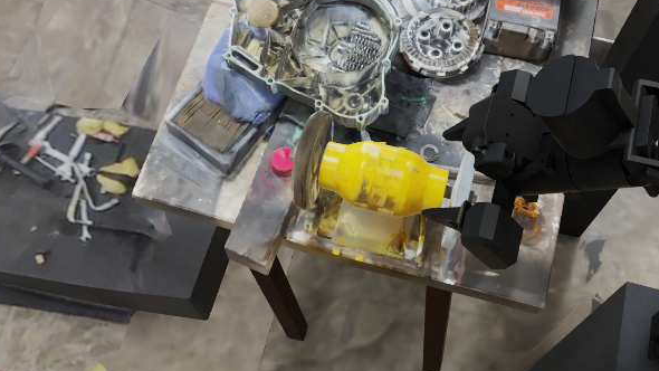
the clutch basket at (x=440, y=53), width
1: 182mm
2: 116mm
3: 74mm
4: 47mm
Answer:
2
